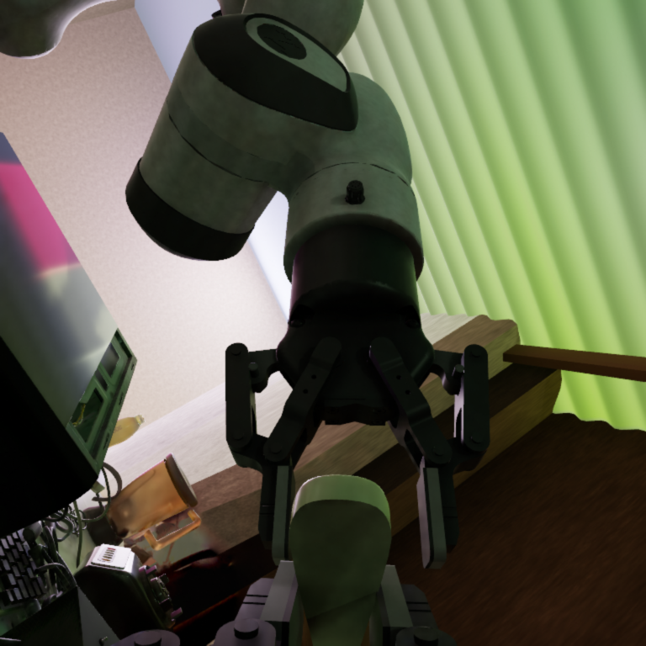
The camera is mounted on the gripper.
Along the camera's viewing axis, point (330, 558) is 117mm out.
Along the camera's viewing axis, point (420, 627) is 105mm out.
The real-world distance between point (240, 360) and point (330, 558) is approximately 151mm.
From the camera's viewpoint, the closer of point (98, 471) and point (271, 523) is point (271, 523).
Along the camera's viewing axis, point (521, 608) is 1611mm out.
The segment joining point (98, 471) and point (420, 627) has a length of 560mm.
